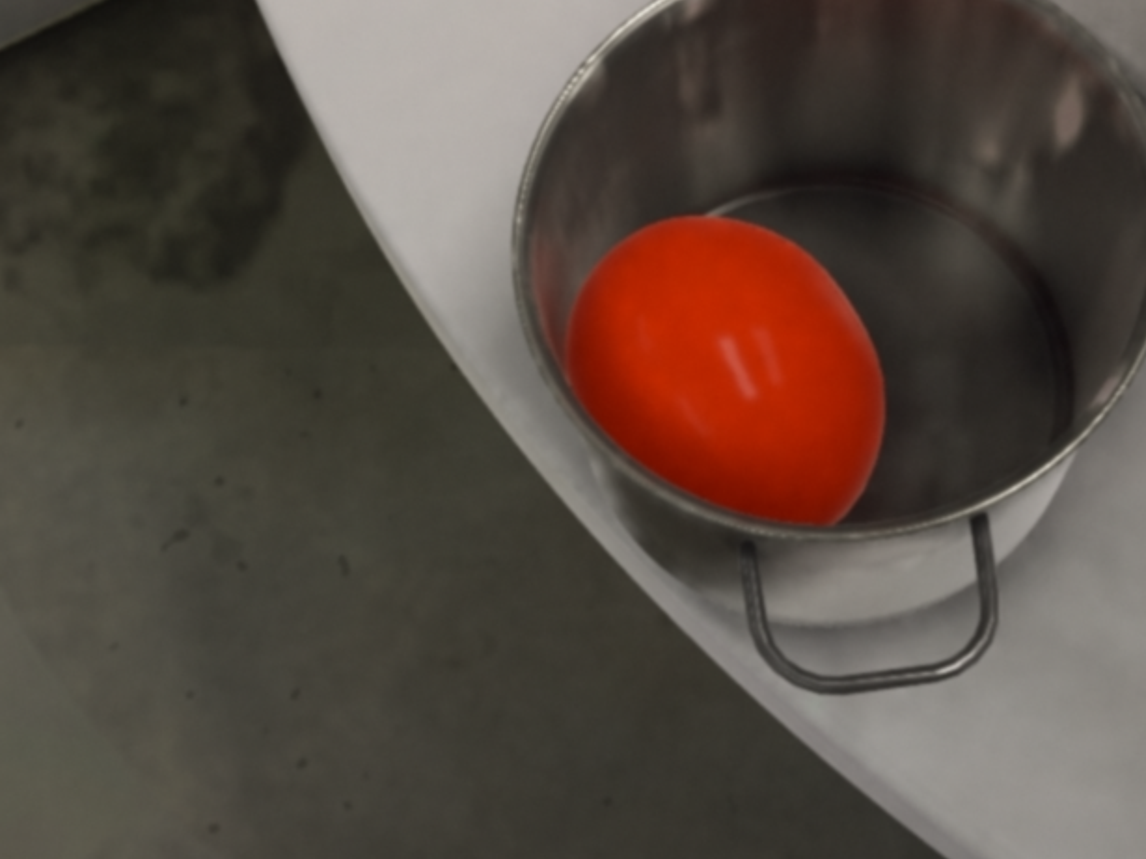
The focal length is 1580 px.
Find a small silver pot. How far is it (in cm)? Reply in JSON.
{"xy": [1040, 189], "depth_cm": 26.6}
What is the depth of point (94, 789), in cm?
102.8
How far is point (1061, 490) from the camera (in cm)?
27.9
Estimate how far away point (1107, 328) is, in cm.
25.0
